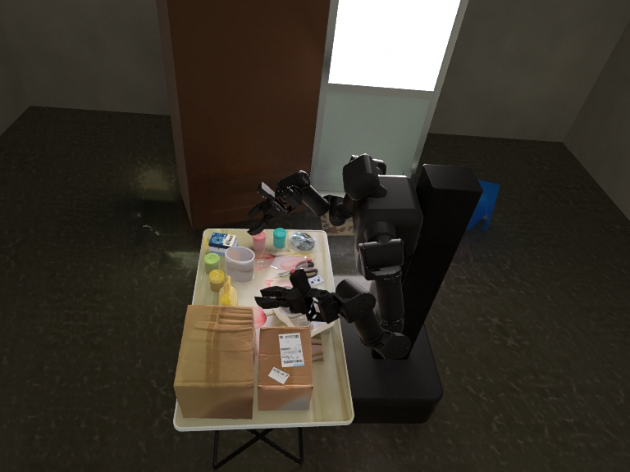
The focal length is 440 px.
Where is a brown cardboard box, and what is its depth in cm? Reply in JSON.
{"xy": [278, 360], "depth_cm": 144.2}
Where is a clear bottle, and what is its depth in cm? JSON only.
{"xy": [285, 265], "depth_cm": 191.6}
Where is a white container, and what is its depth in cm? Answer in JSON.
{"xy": [239, 270], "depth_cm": 182.4}
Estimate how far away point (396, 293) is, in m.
1.405
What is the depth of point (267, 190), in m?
1.730
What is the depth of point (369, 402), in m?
1.954
